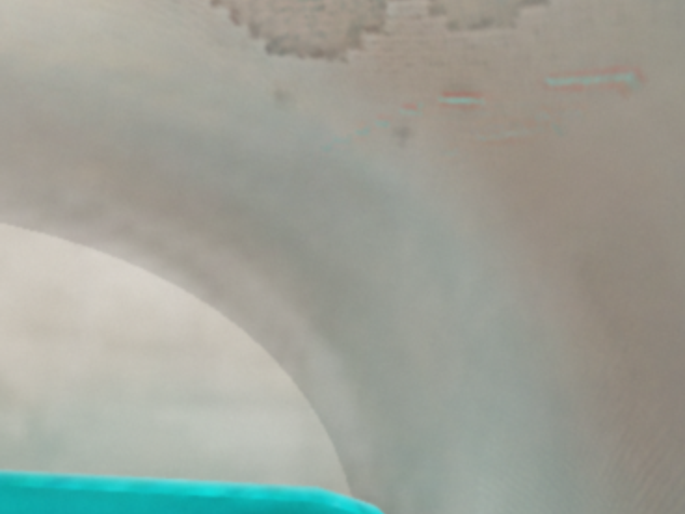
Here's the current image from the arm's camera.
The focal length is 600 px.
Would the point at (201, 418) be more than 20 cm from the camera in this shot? no
